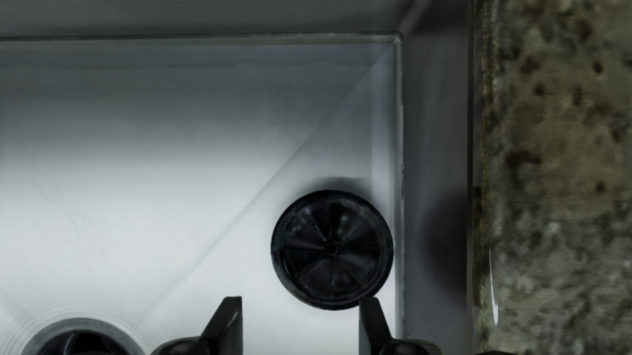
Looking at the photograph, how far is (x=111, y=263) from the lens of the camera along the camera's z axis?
0.332m

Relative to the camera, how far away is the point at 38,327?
337mm

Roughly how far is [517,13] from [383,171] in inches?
6.82

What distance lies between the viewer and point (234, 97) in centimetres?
31.8

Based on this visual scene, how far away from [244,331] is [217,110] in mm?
177

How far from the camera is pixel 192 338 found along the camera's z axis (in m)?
0.112

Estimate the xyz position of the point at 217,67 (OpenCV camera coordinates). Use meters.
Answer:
(-0.075, -0.084, 0.316)

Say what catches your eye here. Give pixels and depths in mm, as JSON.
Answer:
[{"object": "black sink stopper", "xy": [313, 264], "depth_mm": 303}]

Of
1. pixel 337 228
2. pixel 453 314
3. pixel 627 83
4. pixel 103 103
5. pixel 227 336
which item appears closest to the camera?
pixel 227 336

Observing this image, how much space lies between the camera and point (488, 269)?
166 millimetres

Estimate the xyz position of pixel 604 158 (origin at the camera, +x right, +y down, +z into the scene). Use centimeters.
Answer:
(11.3, -0.8, 16.2)

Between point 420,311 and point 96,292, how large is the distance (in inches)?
10.00

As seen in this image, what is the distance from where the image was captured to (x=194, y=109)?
0.319m

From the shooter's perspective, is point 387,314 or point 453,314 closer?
point 453,314

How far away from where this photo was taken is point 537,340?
0.546ft

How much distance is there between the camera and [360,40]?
0.311m

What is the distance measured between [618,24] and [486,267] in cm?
10.6

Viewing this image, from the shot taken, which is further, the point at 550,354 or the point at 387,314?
the point at 387,314
